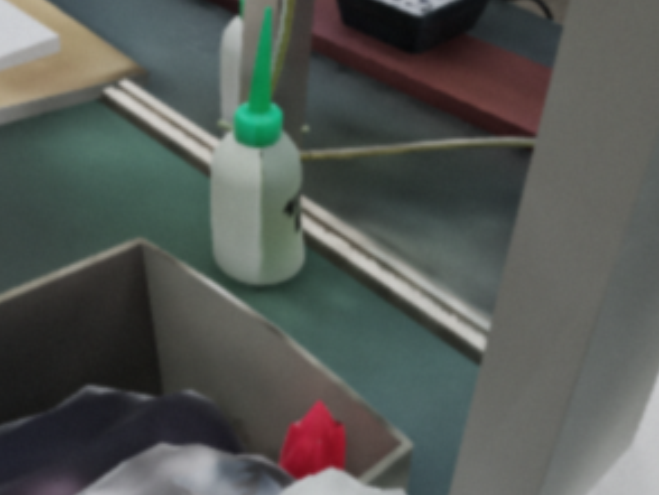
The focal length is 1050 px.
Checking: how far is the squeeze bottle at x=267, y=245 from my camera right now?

655 millimeters

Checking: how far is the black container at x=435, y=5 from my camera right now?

932 millimeters

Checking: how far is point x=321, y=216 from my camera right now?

728 millimeters

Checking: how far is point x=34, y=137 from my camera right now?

794 millimeters

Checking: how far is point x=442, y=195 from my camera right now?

778 millimeters

